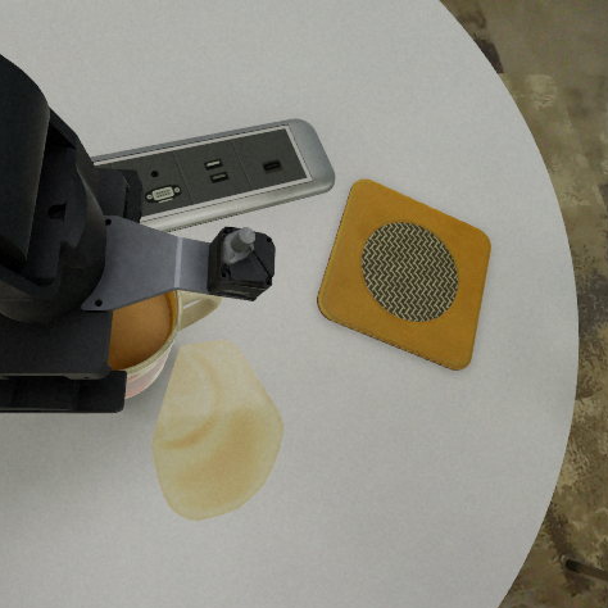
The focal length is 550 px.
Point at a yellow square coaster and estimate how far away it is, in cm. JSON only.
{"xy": [384, 276], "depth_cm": 50.2}
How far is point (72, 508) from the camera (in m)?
0.378
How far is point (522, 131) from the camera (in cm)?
61.5
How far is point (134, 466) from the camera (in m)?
0.397
